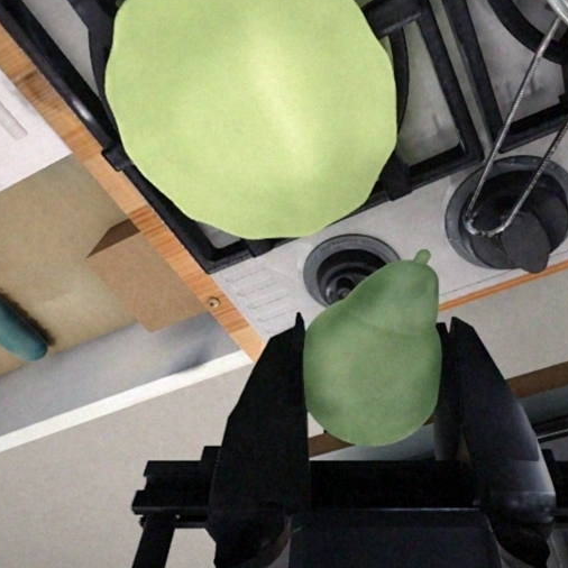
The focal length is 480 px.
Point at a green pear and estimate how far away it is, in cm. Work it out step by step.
Location: (382, 345)
Opposite edges: (368, 276), (376, 445)
Apparent size = √((376 - 368)² + (445 - 276)²) = 169 px
True size ≈ 4.2 cm
Distance = focal length · true size / apparent size = 480 · 4.2 / 169 = 11.9 cm
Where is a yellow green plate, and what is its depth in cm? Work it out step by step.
Location: (231, 98)
Opposite edges: (106, 98), (395, 88)
Apparent size = √((395 - 106)² + (98 - 88)²) = 289 px
True size ≈ 9.6 cm
Distance = focal length · true size / apparent size = 480 · 9.6 / 289 = 15.9 cm
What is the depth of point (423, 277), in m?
0.12
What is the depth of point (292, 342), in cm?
12.1
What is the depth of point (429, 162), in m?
0.20
